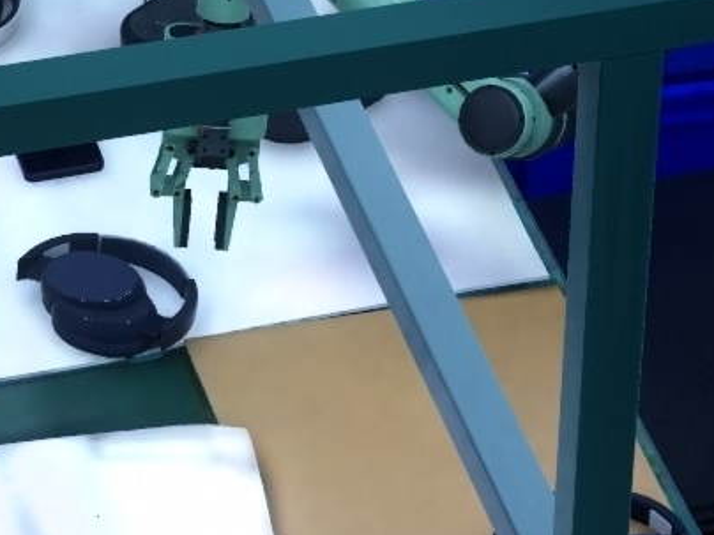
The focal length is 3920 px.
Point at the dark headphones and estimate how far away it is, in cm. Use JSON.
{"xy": [117, 327], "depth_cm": 355.9}
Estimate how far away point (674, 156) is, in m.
4.585
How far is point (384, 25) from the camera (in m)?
2.227
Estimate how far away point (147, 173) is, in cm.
379.9
